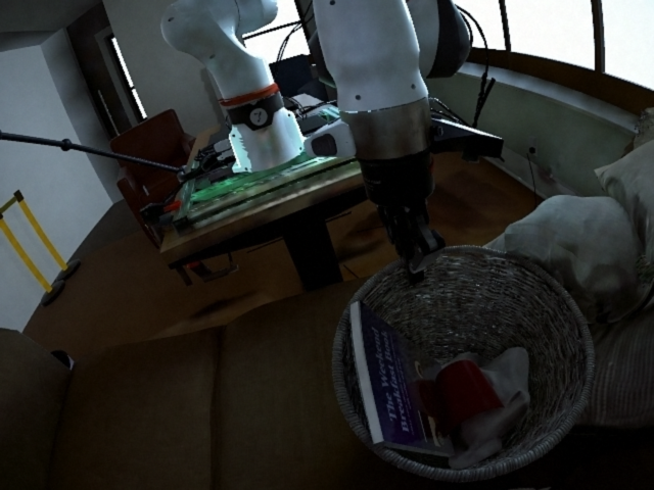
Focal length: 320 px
<question>Looking at this photo, would you say the grey wicker basket @ [531, 433] is nearer to the camera than point [279, 197]? (Y/N)</question>
<answer>Y</answer>
<question>Depth reading at point [337, 314] (centimeters)?</question>
<answer>Approx. 66.8 centimetres</answer>
<question>Along the viewing direction, how far away is the blue book @ [383, 374] (centimeters)?</question>
<answer>Approx. 29.2 centimetres</answer>
<question>Can you tell me whether point [347, 110] or point [161, 313] is closer to the camera?</question>
<answer>Point [347, 110]</answer>
<question>How far is point [168, 289] from me, looking through this camera (centimeters)?</question>
<answer>Approx. 178.3 centimetres</answer>
<question>distance from camera to point [594, 246] (centimeters)?</question>
<answer>Approx. 30.0 centimetres</answer>
<question>what depth is point [516, 231] at
Measure in centimeters.</question>
<answer>Approx. 33.0 centimetres</answer>
